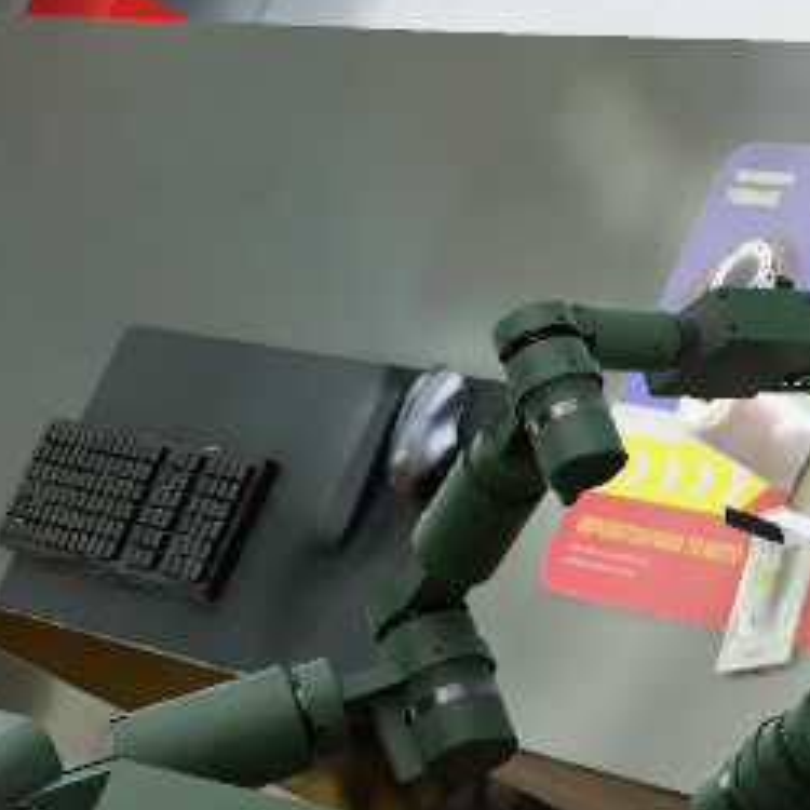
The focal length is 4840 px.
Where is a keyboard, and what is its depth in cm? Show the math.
Location: (160, 513)
Endpoints: (119, 576), (154, 437)
Span in pixels = sqrt((154 - 119)**2 + (576 - 437)**2) = 143 px
Real span ~ 13.3 cm
Distance = focal length * real span / span in pixels = 4840 * 13.3 / 143 = 450.2 cm
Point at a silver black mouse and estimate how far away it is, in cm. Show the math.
Location: (416, 445)
Endpoints: (406, 491), (448, 366)
Span in pixels = sqrt((448 - 406)**2 + (491 - 366)**2) = 132 px
Real span ~ 11.5 cm
Distance = focal length * real span / span in pixels = 4840 * 11.5 / 132 = 421.7 cm
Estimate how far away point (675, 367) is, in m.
3.259
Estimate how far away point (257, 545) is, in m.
4.166
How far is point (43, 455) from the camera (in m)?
4.501
